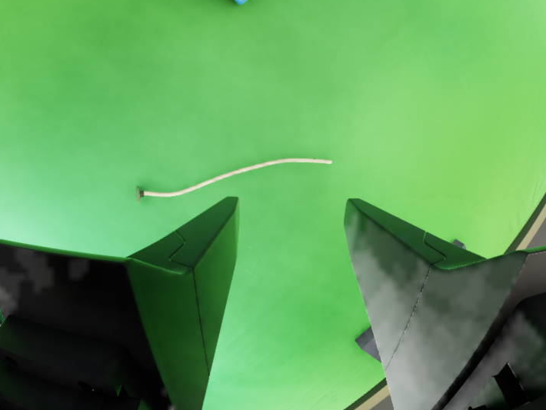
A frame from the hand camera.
Along the camera's viewing axis, the surface at (16, 207) is 153mm out.
Relative to the camera, the surface at (157, 38) sits at a depth of 147mm.
The surface at (388, 291) is farther from the camera than the surface at (181, 270) by 21mm.
Of the surface at (377, 185) and the surface at (66, 202), the one with the larger depth is the surface at (377, 185).
The depth of the surface at (510, 248) is 352mm.
